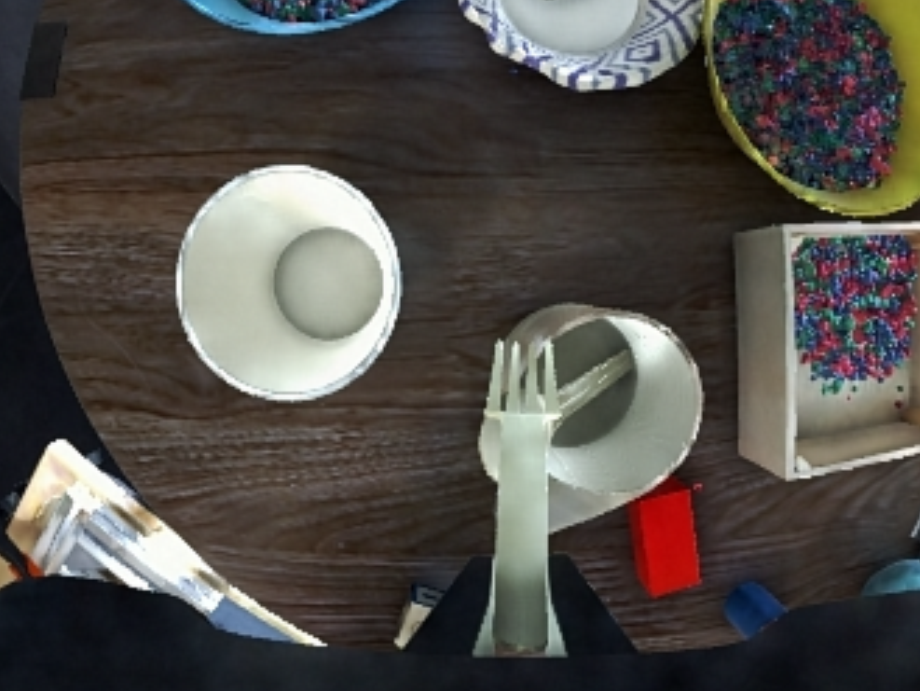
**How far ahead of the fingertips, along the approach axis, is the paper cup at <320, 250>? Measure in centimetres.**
23.6cm

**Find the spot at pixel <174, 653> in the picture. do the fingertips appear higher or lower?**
higher

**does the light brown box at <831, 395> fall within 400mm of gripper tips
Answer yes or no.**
yes

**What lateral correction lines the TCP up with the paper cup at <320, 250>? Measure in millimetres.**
105mm to the left

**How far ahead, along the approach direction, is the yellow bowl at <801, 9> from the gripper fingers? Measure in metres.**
0.303m

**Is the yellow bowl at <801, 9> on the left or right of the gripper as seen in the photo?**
right

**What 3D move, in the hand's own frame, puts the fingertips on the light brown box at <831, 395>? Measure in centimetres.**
19.1cm to the right / 10.0cm down / 24.5cm forward

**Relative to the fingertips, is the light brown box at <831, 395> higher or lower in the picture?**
higher

